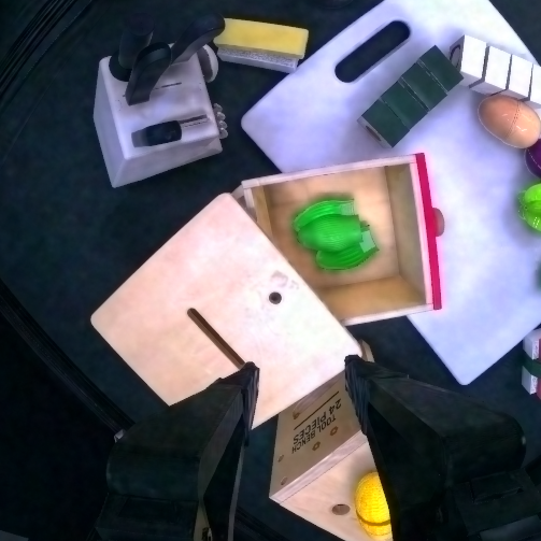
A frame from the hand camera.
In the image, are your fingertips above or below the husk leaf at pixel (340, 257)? In the image, the fingertips are below the husk leaf at pixel (340, 257).
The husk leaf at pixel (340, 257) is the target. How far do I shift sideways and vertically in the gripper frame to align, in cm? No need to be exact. It's 5 centimeters right and 3 centimeters down in the gripper's frame.
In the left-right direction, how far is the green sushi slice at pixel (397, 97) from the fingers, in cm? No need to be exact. Roughly 9 centimeters right.
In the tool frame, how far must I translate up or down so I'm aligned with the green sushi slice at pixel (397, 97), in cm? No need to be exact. Move the gripper 11 centimeters up.
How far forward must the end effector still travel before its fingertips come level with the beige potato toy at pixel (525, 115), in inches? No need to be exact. 7 inches ahead.
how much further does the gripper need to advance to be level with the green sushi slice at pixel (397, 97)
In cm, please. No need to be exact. 19 centimeters.
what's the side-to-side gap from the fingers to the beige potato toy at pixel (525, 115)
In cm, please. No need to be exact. 20 centimeters right, roughly.
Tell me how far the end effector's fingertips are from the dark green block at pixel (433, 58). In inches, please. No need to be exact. Approximately 11 inches.
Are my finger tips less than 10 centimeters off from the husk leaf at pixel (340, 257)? No
